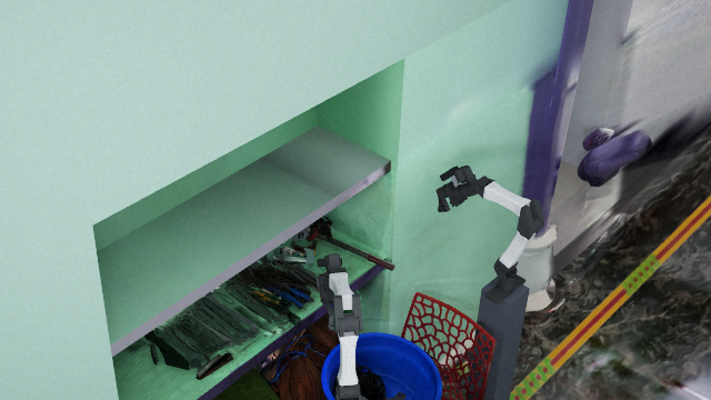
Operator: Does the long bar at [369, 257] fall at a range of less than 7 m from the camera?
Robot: yep
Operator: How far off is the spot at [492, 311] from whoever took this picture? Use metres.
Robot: 4.09 m
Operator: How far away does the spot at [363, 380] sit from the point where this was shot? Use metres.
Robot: 4.18 m
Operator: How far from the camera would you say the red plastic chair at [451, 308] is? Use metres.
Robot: 4.18 m
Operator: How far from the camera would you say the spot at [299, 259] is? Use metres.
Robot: 4.14 m
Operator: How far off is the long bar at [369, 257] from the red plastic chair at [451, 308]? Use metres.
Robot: 0.40 m
